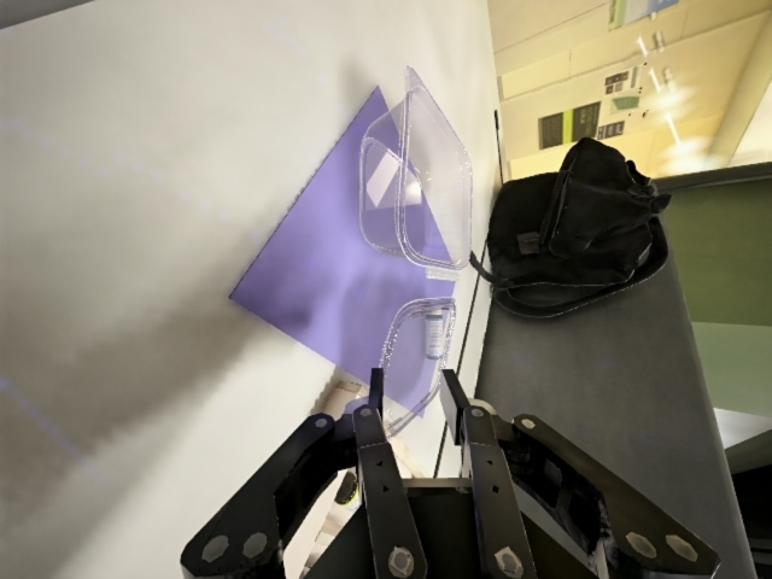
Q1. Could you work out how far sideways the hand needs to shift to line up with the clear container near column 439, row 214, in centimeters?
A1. 5.7 cm to the right.

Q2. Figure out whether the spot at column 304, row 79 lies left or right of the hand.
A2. Left.

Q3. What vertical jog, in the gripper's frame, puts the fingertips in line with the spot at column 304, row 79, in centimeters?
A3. 20.0 cm up.

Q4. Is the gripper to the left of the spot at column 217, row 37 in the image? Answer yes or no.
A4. No.

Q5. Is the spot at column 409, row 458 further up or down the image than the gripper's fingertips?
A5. Down.

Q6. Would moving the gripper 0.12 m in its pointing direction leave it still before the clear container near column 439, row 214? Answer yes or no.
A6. Yes.

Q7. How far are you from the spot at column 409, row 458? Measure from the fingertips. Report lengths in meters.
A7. About 0.198 m.

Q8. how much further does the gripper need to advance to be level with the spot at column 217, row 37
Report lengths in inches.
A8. About 1.1 in.

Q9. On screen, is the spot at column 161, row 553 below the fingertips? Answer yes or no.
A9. Yes.

